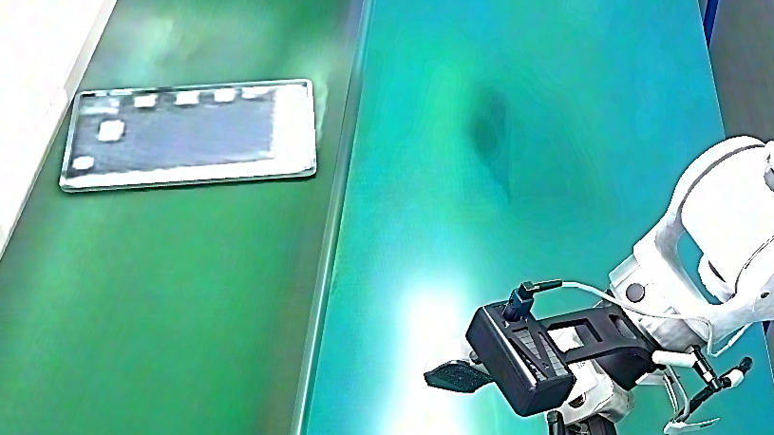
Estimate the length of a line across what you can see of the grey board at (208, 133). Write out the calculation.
True size ≈ 29.4 cm
Edge pixels: (66, 142), (314, 128)
Apparent size = √((314 - 66)² + (142 - 128)²) = 248 px
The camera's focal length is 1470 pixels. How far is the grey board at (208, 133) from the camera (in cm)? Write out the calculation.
Depth = focal length × true size / apparent size = 1470 × 29.4 / 248 = 174.3 cm
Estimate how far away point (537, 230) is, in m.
1.626
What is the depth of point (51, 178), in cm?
172.0
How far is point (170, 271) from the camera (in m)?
1.593
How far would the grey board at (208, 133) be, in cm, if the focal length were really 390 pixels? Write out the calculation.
Depth = focal length × true size / apparent size = 390 × 29.4 / 248 = 46.2 cm
